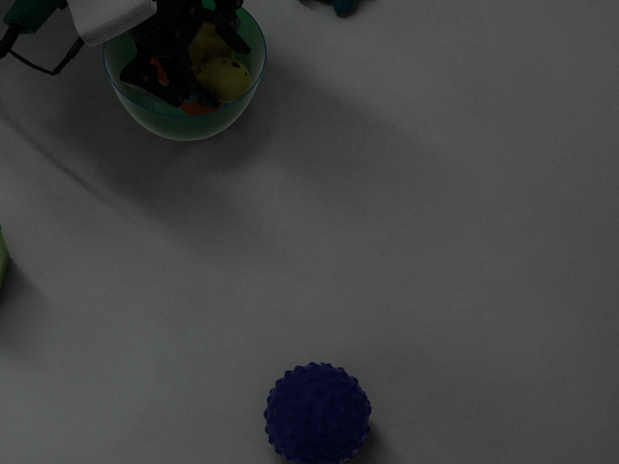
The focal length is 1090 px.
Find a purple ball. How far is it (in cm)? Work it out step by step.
Pixel: (326, 402)
Opposite edges: (275, 382), (359, 449)
Size in pixels = √((359 - 275)² + (449 - 382)²) = 107 px
Actual size ≈ 8.4 cm
Depth = focal length · actual size / size in pixels = 1090 · 8.4 / 107 = 85.6 cm
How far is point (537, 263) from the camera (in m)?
1.018
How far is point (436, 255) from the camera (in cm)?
101.4
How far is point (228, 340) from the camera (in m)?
0.949
